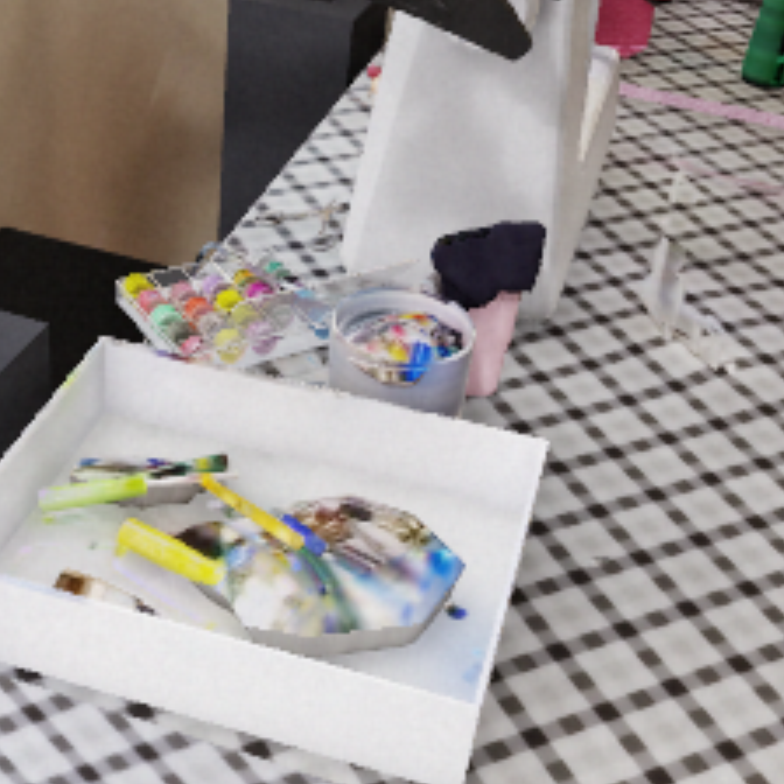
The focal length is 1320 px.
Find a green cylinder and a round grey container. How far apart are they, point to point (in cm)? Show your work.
Green cylinder: pixel (775, 33), depth ≈ 127.4 cm
Round grey container: pixel (449, 397), depth ≈ 74.4 cm
Difference across the image ≈ 51.1 cm
Depth difference = 127.4 - 74.4 = 53.0 cm
Straight-line distance = sqrt(difference across the image^2 + depth difference^2) = sqrt(51.1^2 + 53.0^2) = 73.6 cm
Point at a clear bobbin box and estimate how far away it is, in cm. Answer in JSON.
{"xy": [299, 302], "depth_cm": 78.0}
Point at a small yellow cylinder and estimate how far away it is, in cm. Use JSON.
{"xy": [169, 554], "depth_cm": 67.5}
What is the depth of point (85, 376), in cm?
74.4
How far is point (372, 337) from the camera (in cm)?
74.2
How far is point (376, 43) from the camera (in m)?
1.50
